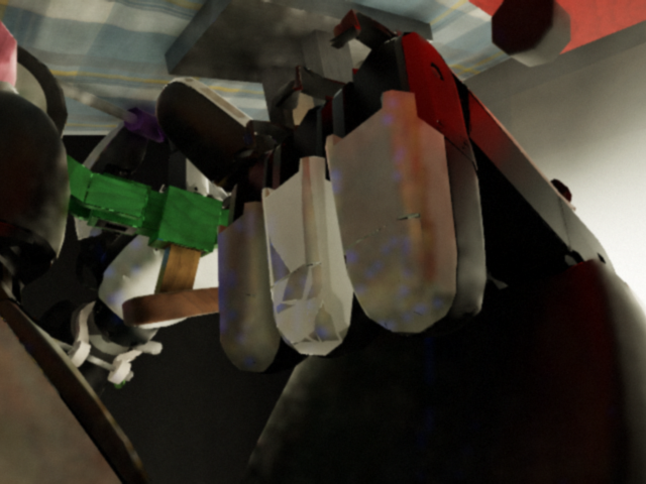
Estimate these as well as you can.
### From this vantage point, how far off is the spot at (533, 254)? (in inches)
Its depth is about 3.4 inches.

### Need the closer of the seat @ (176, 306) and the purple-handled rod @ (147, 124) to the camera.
The seat is nearer.

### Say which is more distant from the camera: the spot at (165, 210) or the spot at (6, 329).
The spot at (165, 210).

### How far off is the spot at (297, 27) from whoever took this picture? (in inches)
That's 9.4 inches.

